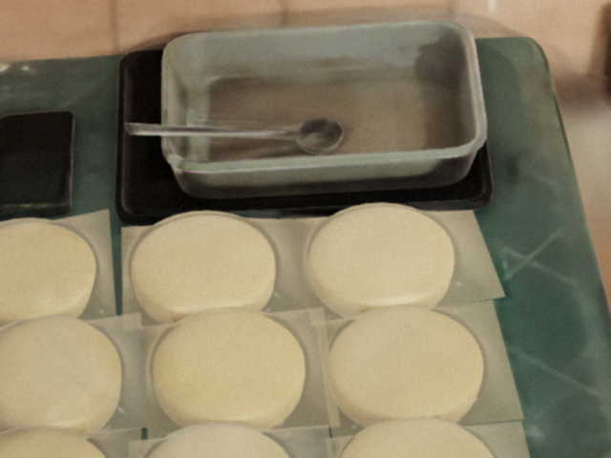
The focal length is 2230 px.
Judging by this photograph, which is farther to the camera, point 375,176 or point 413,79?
point 413,79

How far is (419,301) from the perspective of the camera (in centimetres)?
225.9

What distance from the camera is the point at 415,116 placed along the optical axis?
8.192 ft

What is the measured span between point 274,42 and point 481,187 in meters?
0.300

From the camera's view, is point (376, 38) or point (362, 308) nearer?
point (362, 308)

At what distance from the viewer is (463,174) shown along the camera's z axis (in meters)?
2.409

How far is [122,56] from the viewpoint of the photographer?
2550mm

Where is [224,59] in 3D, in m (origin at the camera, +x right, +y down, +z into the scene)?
(-0.091, -0.192, 2.521)

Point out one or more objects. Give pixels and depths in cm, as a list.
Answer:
- small steel ladle (328, 126): 247.7 cm
- dough disc (463, 387): 216.4 cm

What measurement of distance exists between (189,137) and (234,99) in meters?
0.082

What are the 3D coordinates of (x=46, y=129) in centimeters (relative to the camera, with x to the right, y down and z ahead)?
(-28.8, -11.1, 247.5)

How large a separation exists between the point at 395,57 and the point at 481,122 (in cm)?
18.8

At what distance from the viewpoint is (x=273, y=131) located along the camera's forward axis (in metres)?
2.440

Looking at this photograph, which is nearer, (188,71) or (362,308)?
(362,308)

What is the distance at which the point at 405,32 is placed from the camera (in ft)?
8.269

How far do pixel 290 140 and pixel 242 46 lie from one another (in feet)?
0.427

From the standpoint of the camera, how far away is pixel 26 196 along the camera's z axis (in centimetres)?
239.4

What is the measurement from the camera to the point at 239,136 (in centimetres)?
241.2
